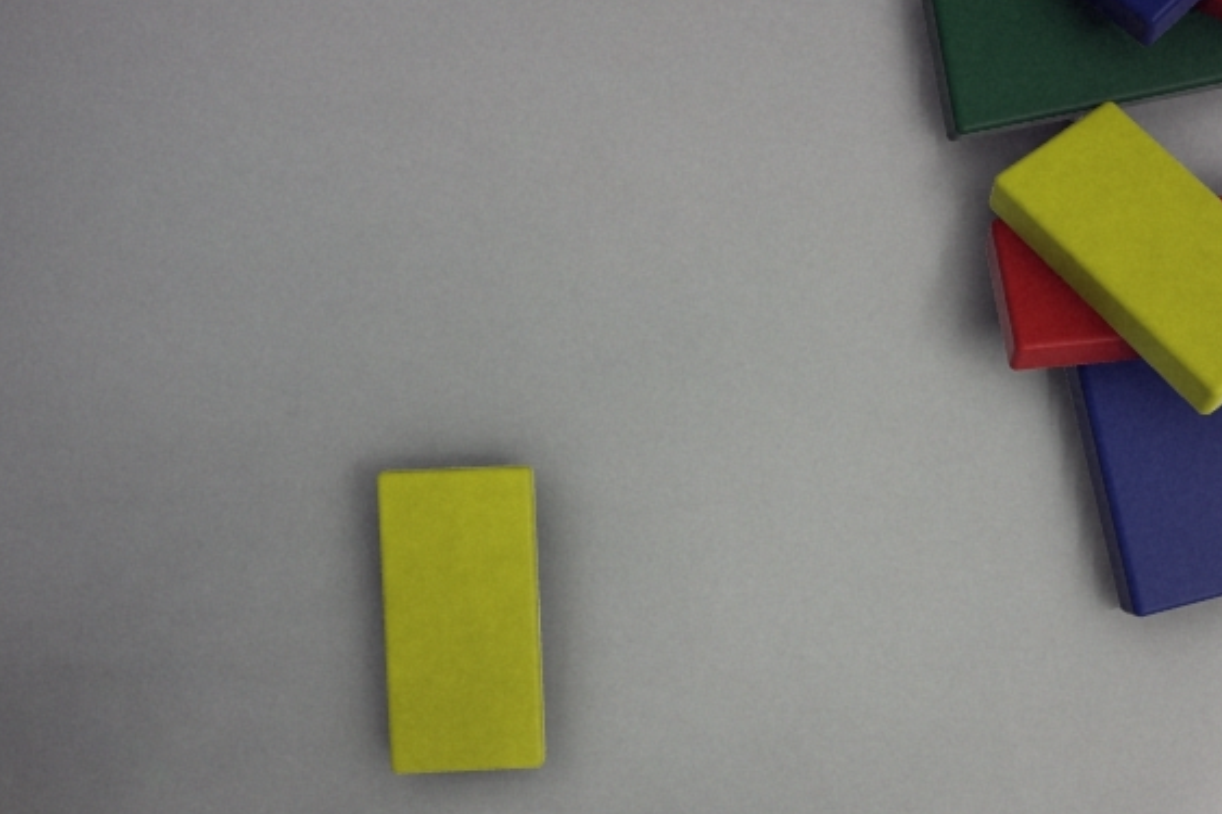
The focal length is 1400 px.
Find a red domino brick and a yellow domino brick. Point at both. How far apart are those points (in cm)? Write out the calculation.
Red domino brick: at (1058, 318), depth ≈ 18.8 cm
Yellow domino brick: at (452, 721), depth ≈ 19.4 cm
Gap in the image plane ≈ 9.9 cm
Depth gap = 19.4 − 18.8 = 0.6 cm
Distance = √(gap in the image plane² + depth gap²) = √(9.9² + 0.6²) = 9.9 cm
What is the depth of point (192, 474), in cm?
19.8
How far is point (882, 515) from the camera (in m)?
0.203
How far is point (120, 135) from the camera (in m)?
0.195
